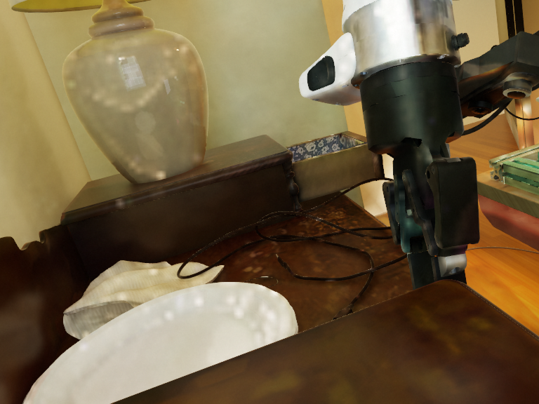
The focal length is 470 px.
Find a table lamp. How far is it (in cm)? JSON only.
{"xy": [125, 108], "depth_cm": 71.9}
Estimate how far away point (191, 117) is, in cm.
78.3
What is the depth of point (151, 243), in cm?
78.1
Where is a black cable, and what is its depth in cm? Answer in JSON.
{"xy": [345, 310], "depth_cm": 50.5}
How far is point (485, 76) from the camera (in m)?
0.358
